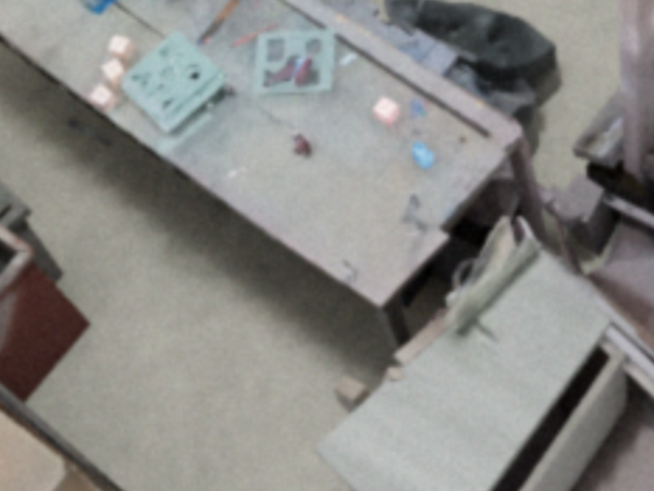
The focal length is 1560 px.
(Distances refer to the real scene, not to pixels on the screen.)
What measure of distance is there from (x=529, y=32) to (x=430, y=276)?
53.4 centimetres

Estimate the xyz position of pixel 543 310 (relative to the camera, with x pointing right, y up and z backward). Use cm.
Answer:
(31.0, -9.3, -222.9)

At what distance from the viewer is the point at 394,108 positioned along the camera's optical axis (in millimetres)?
2587

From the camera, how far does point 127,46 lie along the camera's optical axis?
274.1 centimetres

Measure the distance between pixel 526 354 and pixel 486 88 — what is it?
1.054 metres

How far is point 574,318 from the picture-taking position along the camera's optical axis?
2.214m

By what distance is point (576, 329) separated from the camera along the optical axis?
220.6 centimetres

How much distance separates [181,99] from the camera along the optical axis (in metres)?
2.643

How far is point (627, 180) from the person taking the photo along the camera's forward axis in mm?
2953

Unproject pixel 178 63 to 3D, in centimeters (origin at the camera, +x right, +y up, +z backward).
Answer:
(-25.4, 31.1, -267.4)

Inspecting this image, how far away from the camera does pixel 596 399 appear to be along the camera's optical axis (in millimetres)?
2177

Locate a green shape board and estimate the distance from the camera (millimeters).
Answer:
(296, 49), 2694 millimeters

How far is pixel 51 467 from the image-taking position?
96.07 inches

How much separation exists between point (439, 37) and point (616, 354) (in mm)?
1166
